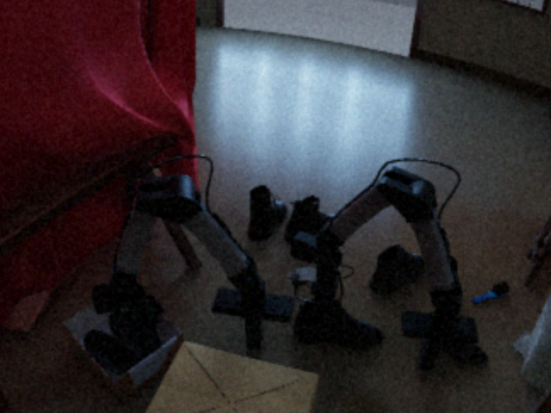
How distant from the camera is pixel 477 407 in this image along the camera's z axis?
99.2cm

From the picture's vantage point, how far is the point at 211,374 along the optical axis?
87.3cm

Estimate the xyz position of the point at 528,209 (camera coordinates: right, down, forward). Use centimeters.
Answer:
(125.3, -1.6, 187.3)

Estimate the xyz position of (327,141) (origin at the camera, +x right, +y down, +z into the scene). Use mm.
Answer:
(286, -364, 2361)

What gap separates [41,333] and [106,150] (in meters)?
0.632

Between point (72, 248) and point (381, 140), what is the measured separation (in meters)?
1.808

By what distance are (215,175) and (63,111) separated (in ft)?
3.665

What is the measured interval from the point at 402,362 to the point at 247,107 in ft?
6.768

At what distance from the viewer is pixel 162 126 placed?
3.767 ft

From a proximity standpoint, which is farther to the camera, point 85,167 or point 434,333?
point 85,167

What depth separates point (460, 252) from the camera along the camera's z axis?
1.570m

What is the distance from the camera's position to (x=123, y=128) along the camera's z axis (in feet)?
3.465

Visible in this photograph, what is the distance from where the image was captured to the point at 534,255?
1379 millimetres

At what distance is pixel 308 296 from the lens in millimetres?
1357

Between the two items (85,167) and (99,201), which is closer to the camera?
(85,167)

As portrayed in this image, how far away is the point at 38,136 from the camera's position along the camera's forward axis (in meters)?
0.895

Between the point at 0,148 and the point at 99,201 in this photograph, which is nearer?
the point at 0,148
